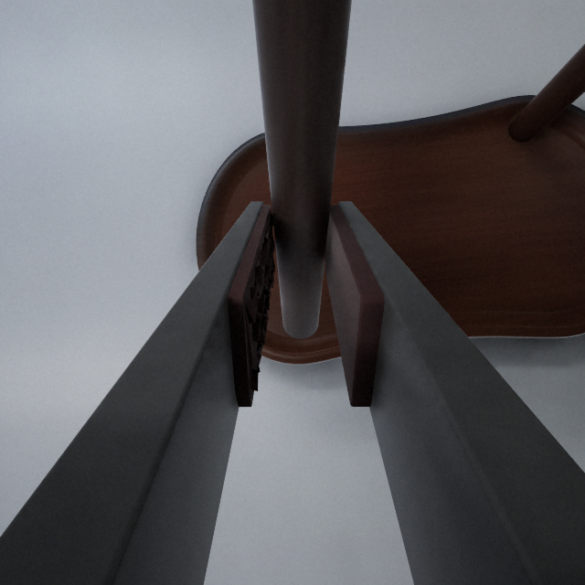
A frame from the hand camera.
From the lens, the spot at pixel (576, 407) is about 188 mm away.
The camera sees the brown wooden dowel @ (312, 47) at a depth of 51 mm.
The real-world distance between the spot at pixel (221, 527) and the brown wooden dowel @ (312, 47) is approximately 223 mm.
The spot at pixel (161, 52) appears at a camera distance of 230 mm.
